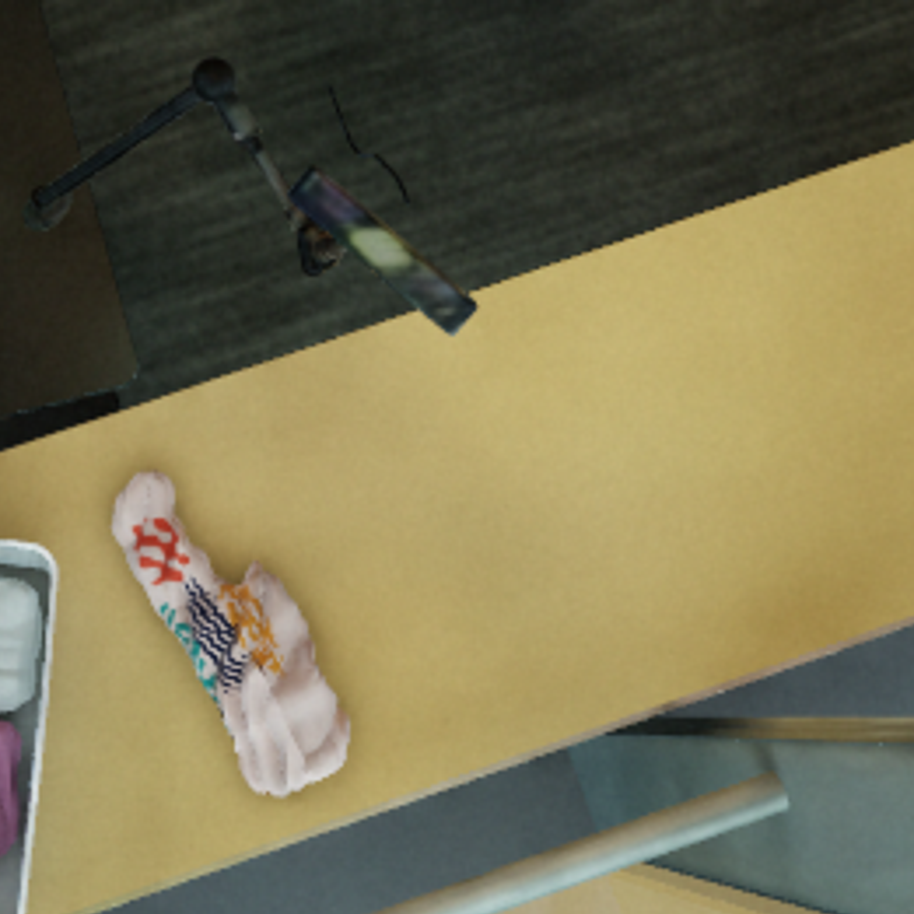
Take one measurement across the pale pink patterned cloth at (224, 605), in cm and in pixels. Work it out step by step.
Real span ≈ 33.7 cm
Edges: (151, 473), (320, 780)
Apparent span = √((320 − 151)² + (780 − 473)²) = 350 px
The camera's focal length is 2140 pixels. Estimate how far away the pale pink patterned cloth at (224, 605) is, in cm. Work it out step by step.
Distance from the camera = focal length × real span ÷ apparent span = 2140 × 33.7 ÷ 350 = 206.1 cm
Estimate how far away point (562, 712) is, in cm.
210.3
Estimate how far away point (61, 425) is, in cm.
283.0
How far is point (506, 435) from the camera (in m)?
2.121
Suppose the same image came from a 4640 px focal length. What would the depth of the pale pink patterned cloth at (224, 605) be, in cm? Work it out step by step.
Distance from the camera = focal length × real span ÷ apparent span = 4640 × 33.7 ÷ 350 = 446.8 cm
